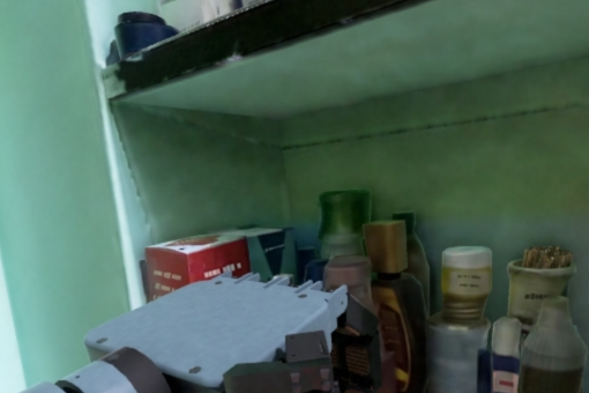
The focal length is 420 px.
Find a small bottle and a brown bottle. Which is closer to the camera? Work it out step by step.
Small bottle: pixel (542, 351), depth ≈ 29.6 cm
Brown bottle: pixel (393, 293), depth ≈ 36.0 cm
Compare the depths: 29.6 < 36.0
Closer to the camera: small bottle
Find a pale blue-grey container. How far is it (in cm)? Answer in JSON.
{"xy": [457, 341], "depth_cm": 34.8}
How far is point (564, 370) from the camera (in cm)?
29.0
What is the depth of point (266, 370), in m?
0.159
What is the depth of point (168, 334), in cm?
20.9
